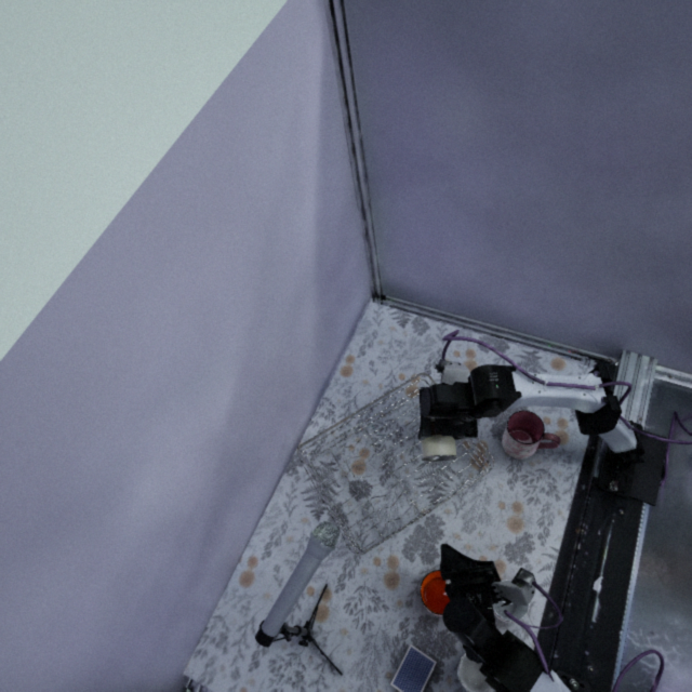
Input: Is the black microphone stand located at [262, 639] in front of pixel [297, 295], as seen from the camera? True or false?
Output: true
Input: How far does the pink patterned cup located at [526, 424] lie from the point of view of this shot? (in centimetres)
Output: 139
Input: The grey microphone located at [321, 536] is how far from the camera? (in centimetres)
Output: 94
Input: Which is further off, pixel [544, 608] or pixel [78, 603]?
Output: pixel [544, 608]
